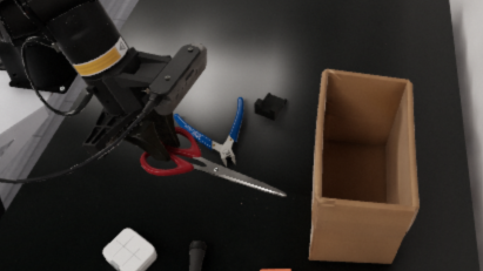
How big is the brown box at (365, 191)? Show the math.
Real size ≈ 22.9 cm
Endpoints: (362, 262), (371, 75)
Size in the image = √((371 - 362)² + (262 - 75)²) = 187 px
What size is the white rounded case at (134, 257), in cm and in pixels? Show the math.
Real size ≈ 5.5 cm
Endpoints: (114, 238), (146, 269)
Size in the image = √((146 - 114)² + (269 - 238)²) = 45 px
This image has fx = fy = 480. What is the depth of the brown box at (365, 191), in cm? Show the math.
Distance = focal length × real size / size in the image = 480 × 22.9 / 187 = 58.8 cm
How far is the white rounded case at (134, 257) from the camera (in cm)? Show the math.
Distance = focal length × real size / size in the image = 480 × 5.5 / 45 = 58.7 cm
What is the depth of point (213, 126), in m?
0.729
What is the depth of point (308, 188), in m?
0.655
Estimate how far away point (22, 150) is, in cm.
163.3
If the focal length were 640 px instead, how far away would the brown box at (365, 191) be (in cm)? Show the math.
Distance = focal length × real size / size in the image = 640 × 22.9 / 187 = 78.4 cm
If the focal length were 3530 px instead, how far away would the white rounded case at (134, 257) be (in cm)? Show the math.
Distance = focal length × real size / size in the image = 3530 × 5.5 / 45 = 431.4 cm
